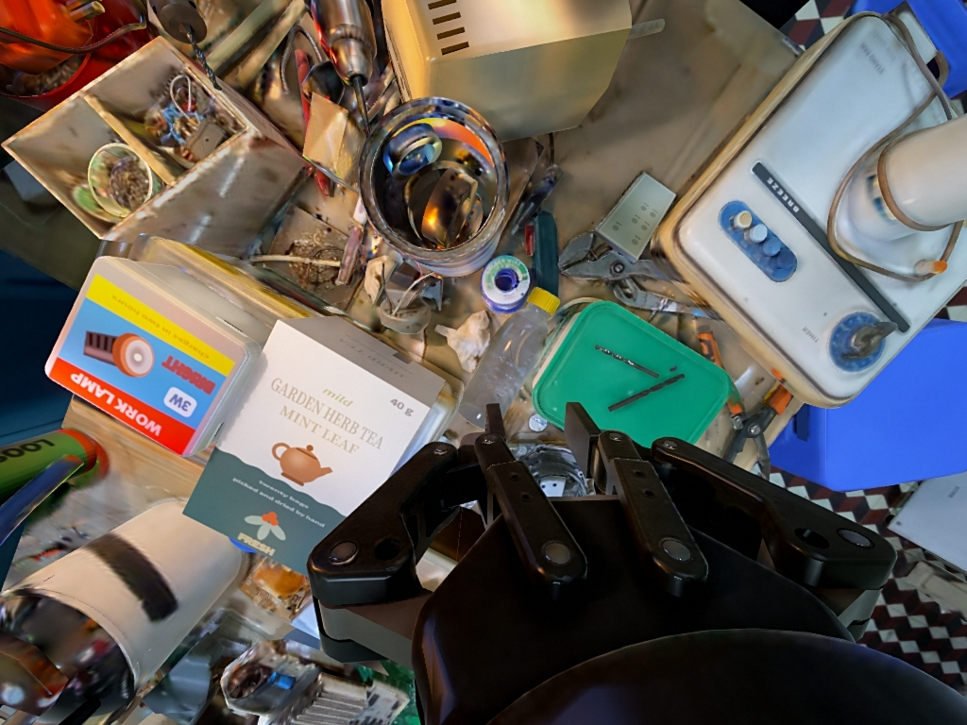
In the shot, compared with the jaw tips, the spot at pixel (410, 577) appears lower.
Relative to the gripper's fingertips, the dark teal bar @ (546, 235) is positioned 47 mm to the right, 116 mm up and 200 mm forward.
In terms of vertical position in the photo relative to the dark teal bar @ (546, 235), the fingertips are further down.
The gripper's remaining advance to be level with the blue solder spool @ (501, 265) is 176 mm.
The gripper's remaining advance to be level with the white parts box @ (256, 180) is 169 mm.
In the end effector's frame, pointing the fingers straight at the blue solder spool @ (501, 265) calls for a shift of 2 mm to the left and 84 mm up.
